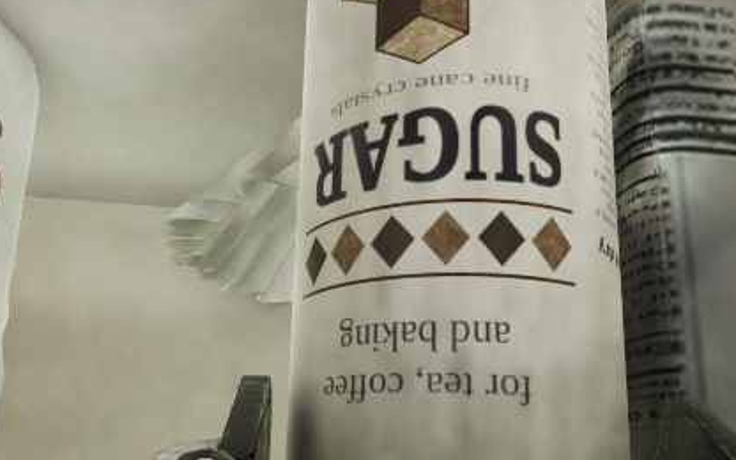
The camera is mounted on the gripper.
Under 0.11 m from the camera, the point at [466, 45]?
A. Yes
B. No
B.
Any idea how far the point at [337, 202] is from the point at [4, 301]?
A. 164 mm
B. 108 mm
A.
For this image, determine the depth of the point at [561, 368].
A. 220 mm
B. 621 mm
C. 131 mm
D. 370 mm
C.
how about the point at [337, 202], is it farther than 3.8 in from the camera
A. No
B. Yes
B.
